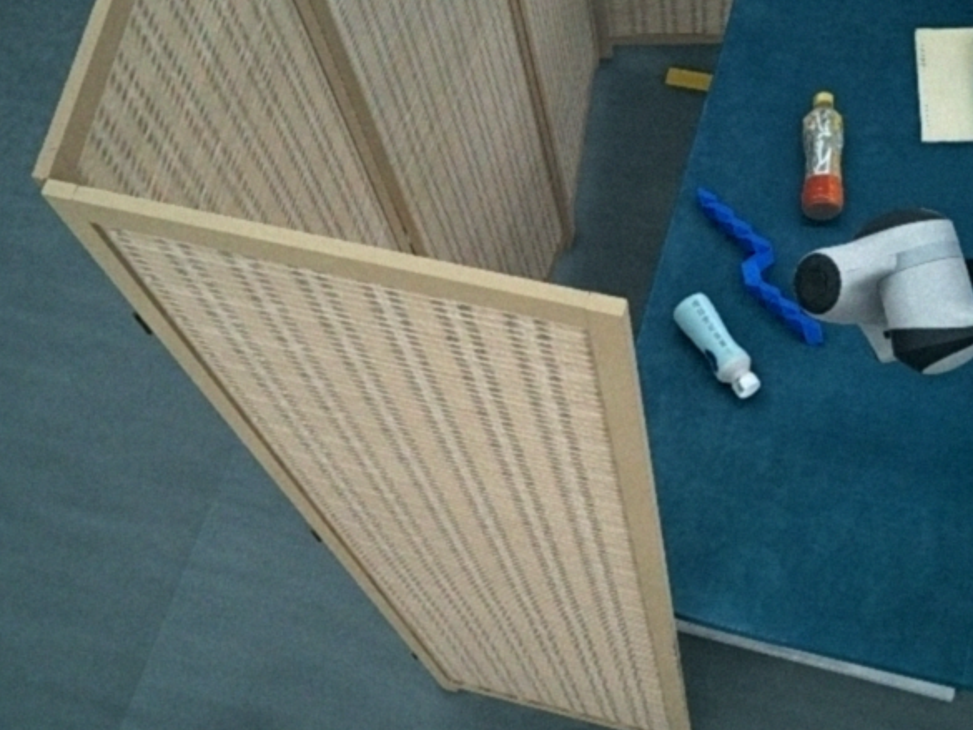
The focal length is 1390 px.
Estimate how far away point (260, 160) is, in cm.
158.2
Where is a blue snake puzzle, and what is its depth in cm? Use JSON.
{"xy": [750, 241], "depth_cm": 211.5}
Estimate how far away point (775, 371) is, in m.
2.064
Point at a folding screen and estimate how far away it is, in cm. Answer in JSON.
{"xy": [428, 383], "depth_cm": 129.5}
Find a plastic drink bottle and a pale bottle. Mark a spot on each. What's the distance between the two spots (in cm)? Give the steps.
Plastic drink bottle: pixel (820, 157), depth ≈ 213.0 cm
Pale bottle: pixel (711, 340), depth ≈ 204.3 cm
Offset in the image plane ≈ 34.0 cm
Depth offset = 213.0 - 204.3 = 8.7 cm
Total distance = sqrt(offset in the image plane^2 + depth offset^2) = sqrt(34.0^2 + 8.7^2) = 35.1 cm
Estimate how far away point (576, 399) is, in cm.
122.4
